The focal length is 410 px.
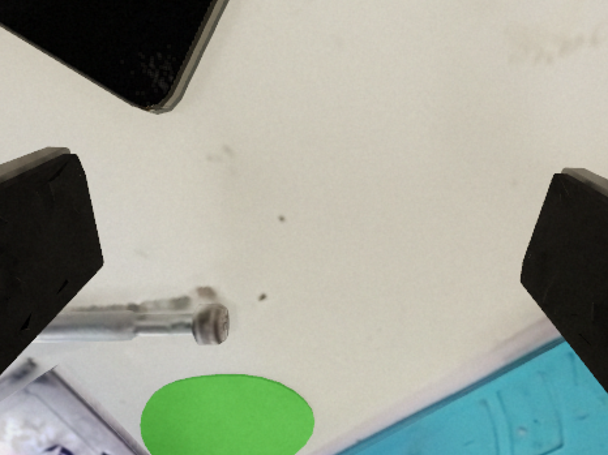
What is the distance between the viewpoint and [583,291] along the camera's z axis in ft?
0.21

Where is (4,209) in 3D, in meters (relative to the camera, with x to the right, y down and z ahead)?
(-0.042, -0.002, 0.059)

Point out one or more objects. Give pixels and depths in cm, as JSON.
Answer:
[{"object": "green oval disc", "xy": [210, 415], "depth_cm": 16.3}, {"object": "silver screwdriver", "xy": [209, 325], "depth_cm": 14.1}]

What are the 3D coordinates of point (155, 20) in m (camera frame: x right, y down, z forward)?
(-0.040, -0.055, 0.115)

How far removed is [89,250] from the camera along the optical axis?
8.1 centimetres

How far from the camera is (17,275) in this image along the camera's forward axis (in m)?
0.06

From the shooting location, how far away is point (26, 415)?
0.535 feet

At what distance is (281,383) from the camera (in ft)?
0.52

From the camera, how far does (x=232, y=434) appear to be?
165 millimetres

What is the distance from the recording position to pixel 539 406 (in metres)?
0.16

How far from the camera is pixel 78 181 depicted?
7.7 centimetres
